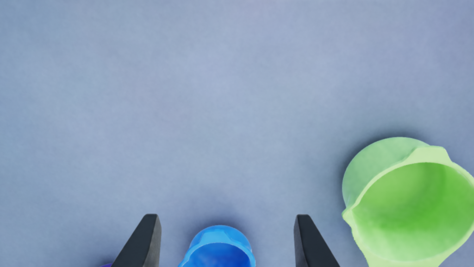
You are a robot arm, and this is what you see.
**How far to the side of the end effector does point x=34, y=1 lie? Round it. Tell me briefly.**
Roughly 13 centimetres to the left for point x=34, y=1.

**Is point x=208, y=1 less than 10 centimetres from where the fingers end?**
No.

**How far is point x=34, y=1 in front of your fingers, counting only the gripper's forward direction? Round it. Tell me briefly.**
It's 16 centimetres.

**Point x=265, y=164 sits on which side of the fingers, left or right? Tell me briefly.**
Right, that's it.

